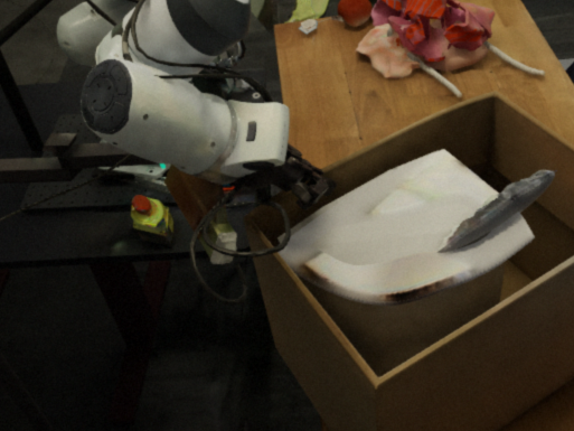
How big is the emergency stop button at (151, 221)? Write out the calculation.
True span ≈ 8.3 cm
Edge pixels: (150, 241), (154, 199)
Span in the image = sqrt((154 - 150)^2 + (241 - 199)^2) = 42 px
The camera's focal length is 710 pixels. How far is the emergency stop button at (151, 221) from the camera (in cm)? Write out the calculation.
Depth = focal length * true span / span in the image = 710 * 8.3 / 42 = 140.3 cm
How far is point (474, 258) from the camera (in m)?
0.79
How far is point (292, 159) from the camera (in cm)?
83.5
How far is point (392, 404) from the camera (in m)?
0.73
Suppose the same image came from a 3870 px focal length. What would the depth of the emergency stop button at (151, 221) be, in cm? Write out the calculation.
Depth = focal length * true span / span in the image = 3870 * 8.3 / 42 = 764.8 cm
